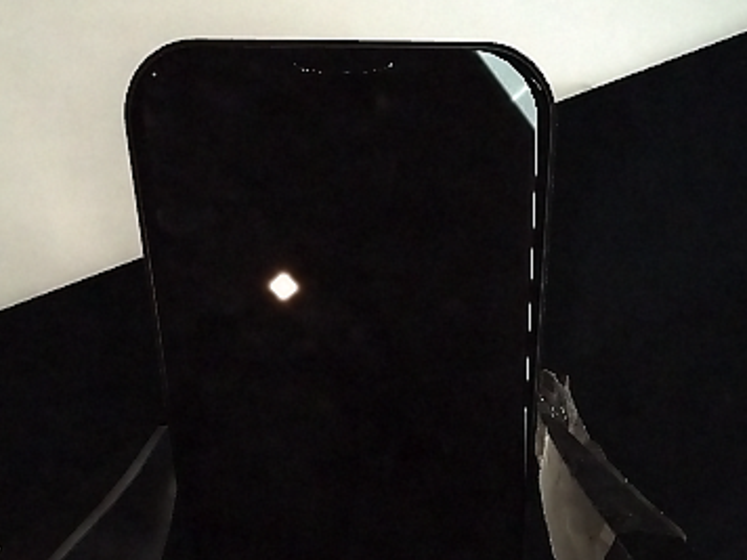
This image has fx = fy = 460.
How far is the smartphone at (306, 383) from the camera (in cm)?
9.9
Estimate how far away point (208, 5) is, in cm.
12.2
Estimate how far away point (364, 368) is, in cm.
9.9
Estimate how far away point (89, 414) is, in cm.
14.7
